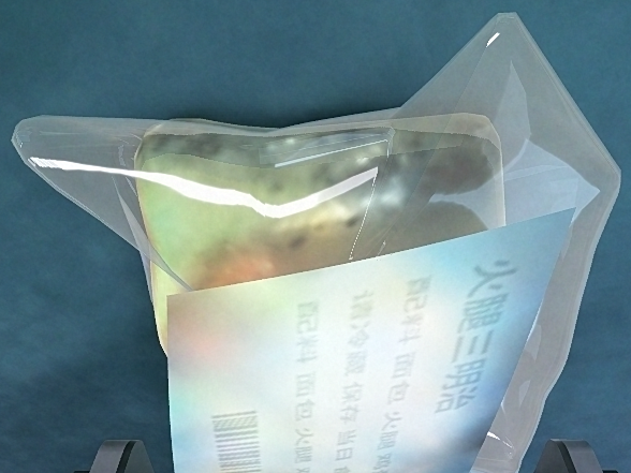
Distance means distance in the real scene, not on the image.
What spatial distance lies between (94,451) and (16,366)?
0.183 ft

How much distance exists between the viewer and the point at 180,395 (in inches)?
4.48

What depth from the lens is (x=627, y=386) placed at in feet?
0.602

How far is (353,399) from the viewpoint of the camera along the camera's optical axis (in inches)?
4.43

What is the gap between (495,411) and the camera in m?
0.120

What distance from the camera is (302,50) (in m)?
0.115

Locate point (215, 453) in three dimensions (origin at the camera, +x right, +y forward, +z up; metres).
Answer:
(-0.024, 0.128, -0.053)

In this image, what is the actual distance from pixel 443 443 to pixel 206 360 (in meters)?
0.063

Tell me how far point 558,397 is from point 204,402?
138mm

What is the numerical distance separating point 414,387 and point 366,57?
0.074 metres

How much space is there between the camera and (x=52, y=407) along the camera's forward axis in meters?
0.199

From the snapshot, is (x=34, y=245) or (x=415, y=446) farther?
(x=34, y=245)

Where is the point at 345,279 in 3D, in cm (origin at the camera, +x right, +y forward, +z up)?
(0.5, 9.3, -0.8)

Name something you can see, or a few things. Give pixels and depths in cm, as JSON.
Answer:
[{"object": "clear bag", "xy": [305, 305], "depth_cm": 9.7}]

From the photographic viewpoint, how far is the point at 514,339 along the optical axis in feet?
0.342

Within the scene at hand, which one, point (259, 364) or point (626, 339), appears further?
point (626, 339)

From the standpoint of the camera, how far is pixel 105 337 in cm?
17.5
